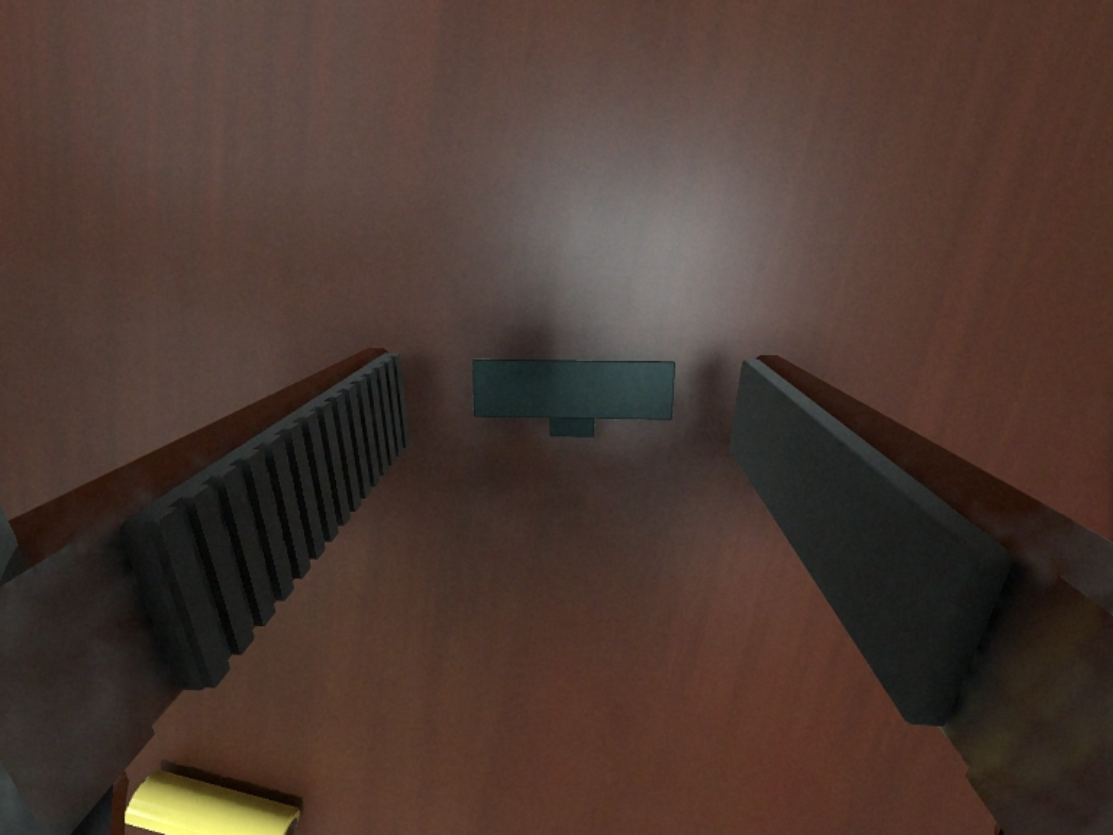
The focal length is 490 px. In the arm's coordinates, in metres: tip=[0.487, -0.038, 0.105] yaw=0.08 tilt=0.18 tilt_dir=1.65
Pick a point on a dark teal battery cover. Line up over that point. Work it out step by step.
Dark teal battery cover: at (518, 392)
Going straight down, the gripper lands at: (571, 378)
Gap right in the image ≈ -0.014 m
Gap up in the image ≈ -0.004 m
Image right, in the arm's axes = (cos(yaw), sin(yaw)) = (cos(0.08), sin(0.08)) = (0.997, 0.080)
Image up, in the arm's axes = (-sin(yaw), cos(yaw)) = (-0.080, 0.997)
Move = gap right × image right + gap up × image up = -0.014 × (0.997, 0.080) + (-0.004) × (-0.080, 0.997) = (-0.014, -0.005) m
New position = tip + move = (0.487, -0.038) + (-0.014, -0.005) = (0.473, -0.043) m
Distance to move = √((-0.014)² + (-0.005)²) = 0.015 m
Already lined up (within 0.02 m)? 0.015 < 0.02, so yes
